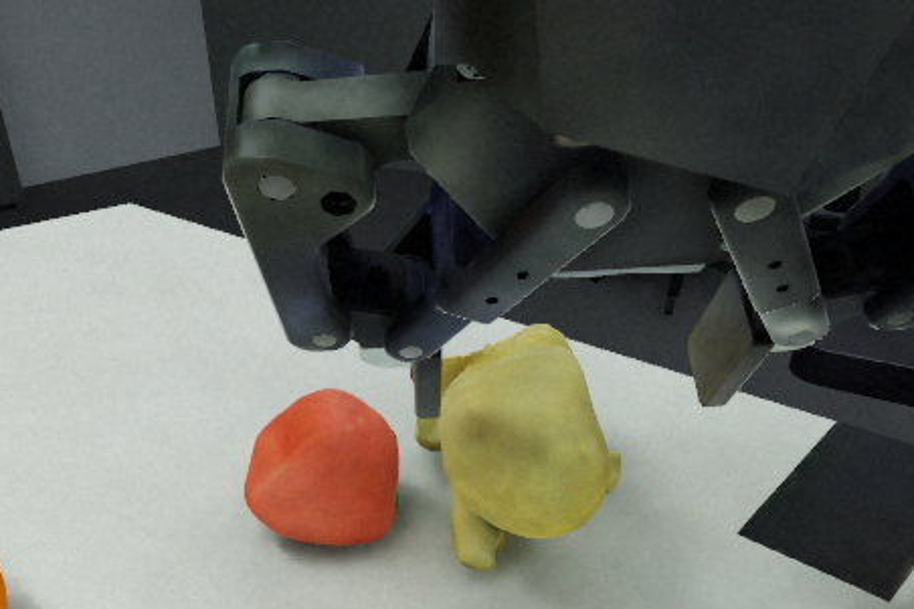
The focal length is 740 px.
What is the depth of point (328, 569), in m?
0.249
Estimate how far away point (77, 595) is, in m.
0.240
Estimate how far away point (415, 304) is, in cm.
15.2
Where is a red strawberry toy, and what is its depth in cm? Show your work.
Position in the image: (340, 462)
Endpoints: (321, 390), (321, 544)
Span in the image = 544 - 390 = 154 px
Real span ≈ 5.1 cm
Depth = focal length · real span / span in the image = 740 · 5.1 / 154 = 24.5 cm
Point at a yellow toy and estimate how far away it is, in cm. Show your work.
Position in the image: (516, 403)
Endpoints: (447, 473), (592, 408)
Span in the image = √((592 - 447)² + (473 - 408)²) = 159 px
Real span ≈ 4.6 cm
Depth = focal length · real span / span in the image = 740 · 4.6 / 159 = 21.4 cm
